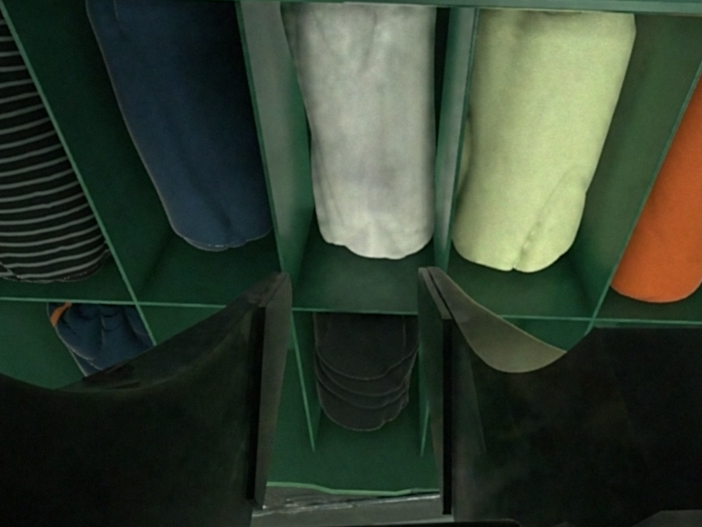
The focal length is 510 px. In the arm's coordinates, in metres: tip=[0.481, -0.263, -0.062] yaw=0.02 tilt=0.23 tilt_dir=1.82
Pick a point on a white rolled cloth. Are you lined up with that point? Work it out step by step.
White rolled cloth: pixel (351, 77)
Where the gripper would land: (364, 186)
Offset right in the picture ≈ -0.003 m
Offset up in the picture ≈ 0.035 m
Picture right, in the arm's axes = (cos(yaw), sin(yaw)) = (cos(0.02), sin(0.02)) = (1.000, 0.020)
Picture up, in the arm's axes = (-sin(yaw), cos(yaw)) = (-0.020, 1.000)
Move = offset right * picture right + offset up * picture up = -0.003 * (1.000, 0.020) + 0.035 * (-0.020, 1.000) = (-0.004, 0.035) m
Goal = tip + move = (0.481, -0.263) + (-0.004, 0.035) = (0.477, -0.228) m
Distance to move = sqrt((-0.004)^2 + 0.035^2) = 0.035 m
Lined up (within 0.02 m)? 0.035 >= 0.02, so no
